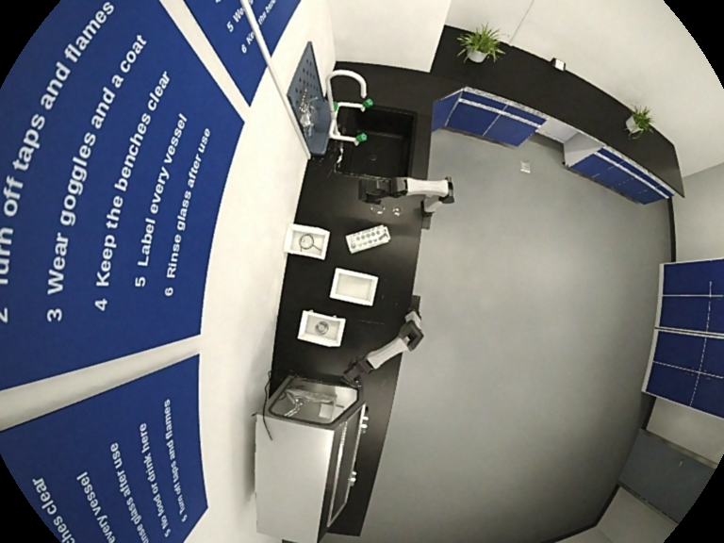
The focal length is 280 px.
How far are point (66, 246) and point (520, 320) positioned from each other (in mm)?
2876

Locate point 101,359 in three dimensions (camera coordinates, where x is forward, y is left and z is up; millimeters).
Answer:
(328, 468, -158)

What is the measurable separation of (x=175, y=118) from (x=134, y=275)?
33.5cm

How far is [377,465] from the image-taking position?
149.7 cm

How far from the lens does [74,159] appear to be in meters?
0.227

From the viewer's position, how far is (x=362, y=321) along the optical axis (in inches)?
60.73

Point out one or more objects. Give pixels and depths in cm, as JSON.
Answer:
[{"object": "white bin", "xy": [363, 293], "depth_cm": 154.6}, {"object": "cupboard drawer", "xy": [520, 109], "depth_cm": 173.9}, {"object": "white test tube rack", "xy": [368, 235], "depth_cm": 155.8}, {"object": "cupboard door", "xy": [479, 123], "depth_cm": 210.4}, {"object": "green potted plant", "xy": [475, 53], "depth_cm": 153.7}]

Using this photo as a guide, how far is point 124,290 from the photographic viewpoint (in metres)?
0.394

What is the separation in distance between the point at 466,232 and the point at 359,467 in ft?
6.728

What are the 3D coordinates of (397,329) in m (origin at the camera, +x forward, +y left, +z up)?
(1.540, -0.199, -0.326)

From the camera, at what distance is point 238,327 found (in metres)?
1.013

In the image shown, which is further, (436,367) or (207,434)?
(436,367)

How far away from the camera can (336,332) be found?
1536mm

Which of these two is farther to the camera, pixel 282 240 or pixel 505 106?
pixel 505 106

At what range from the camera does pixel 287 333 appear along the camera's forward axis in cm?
153.9

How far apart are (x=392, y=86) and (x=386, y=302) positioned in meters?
1.442

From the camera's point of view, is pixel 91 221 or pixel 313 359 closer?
pixel 91 221

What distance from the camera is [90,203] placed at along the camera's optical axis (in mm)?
280
